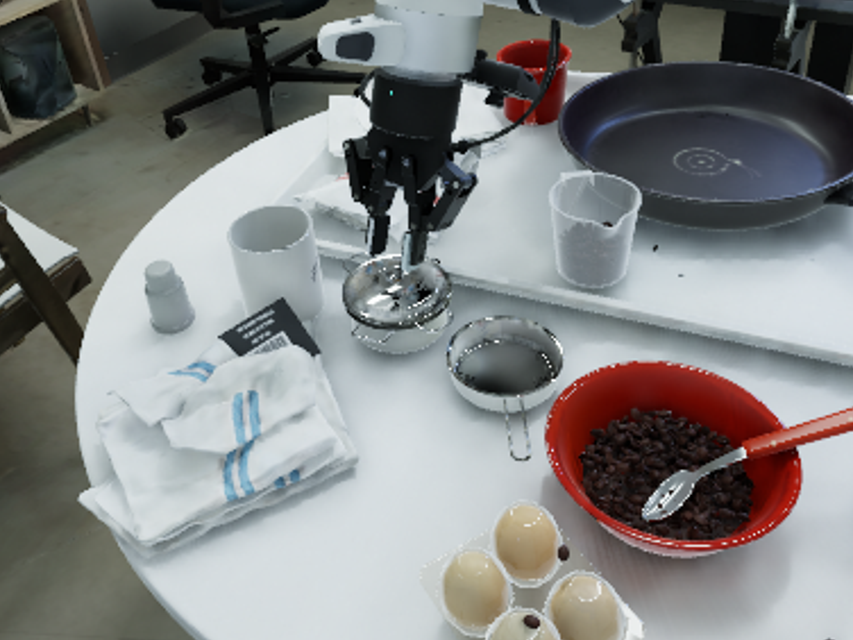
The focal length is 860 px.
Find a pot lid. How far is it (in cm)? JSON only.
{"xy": [389, 284], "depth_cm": 78.7}
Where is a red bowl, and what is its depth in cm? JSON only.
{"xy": [690, 402], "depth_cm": 65.1}
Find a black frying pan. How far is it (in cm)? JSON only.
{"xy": [724, 123], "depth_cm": 101.6}
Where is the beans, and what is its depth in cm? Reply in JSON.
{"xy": [604, 480], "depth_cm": 62.1}
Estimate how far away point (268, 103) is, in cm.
269.1
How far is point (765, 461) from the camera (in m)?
0.597
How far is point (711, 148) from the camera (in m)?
0.975
